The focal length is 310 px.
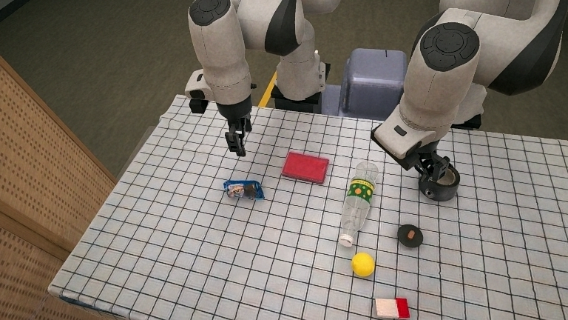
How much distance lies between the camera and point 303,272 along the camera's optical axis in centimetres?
73.5

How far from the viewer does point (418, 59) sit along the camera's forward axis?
41.3cm

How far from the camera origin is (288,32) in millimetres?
550

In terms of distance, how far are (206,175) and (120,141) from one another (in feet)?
4.704

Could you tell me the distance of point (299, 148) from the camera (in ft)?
3.153

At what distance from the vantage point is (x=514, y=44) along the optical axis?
0.421m

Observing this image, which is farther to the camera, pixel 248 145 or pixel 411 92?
pixel 248 145

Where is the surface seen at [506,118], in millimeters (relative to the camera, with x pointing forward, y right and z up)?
(1930, 1377, 258)

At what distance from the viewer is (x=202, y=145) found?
997 millimetres

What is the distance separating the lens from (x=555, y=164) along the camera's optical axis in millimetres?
859

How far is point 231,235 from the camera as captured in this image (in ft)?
2.641

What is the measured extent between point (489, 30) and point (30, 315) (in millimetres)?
1273

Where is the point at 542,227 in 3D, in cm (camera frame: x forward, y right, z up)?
(75.7, 62.7, -16.2)

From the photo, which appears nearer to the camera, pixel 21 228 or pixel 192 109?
pixel 192 109

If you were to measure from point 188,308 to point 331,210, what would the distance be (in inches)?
16.34

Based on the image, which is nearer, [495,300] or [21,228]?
[495,300]

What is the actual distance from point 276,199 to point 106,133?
5.740ft

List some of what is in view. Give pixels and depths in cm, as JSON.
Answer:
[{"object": "black lid", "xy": [411, 235], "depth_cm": 74.7}, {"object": "clear plastic bottle", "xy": [353, 215], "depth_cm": 74.9}, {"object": "blue snack packet", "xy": [252, 187], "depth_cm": 84.0}, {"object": "red flat case", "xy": [306, 167], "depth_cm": 89.7}, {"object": "yellow ball", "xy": [365, 263], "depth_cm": 68.8}]
